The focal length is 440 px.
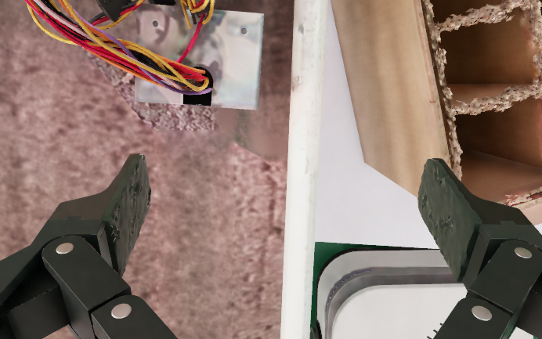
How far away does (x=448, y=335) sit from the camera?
87 millimetres

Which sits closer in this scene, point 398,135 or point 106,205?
point 106,205

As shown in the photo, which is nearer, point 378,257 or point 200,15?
point 200,15

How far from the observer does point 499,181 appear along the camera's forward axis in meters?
0.433

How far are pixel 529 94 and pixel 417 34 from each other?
0.387 feet

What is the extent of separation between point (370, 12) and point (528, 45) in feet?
0.502

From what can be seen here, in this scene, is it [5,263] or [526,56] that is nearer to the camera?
[5,263]

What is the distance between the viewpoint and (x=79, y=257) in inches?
4.08

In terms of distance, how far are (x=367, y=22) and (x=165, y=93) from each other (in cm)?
27.5

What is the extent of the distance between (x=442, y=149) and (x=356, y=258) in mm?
871

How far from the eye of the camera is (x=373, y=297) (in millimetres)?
1019

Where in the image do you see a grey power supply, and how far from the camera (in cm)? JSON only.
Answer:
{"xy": [186, 67], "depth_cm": 27.7}

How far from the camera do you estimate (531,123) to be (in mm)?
415

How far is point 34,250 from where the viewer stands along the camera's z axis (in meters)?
0.106

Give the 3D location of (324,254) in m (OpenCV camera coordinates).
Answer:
(0.157, 0.247, 1.287)

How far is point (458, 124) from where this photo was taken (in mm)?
567

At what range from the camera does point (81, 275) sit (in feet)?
0.323

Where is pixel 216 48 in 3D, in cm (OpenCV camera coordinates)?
(-3.6, -8.0, 29.4)
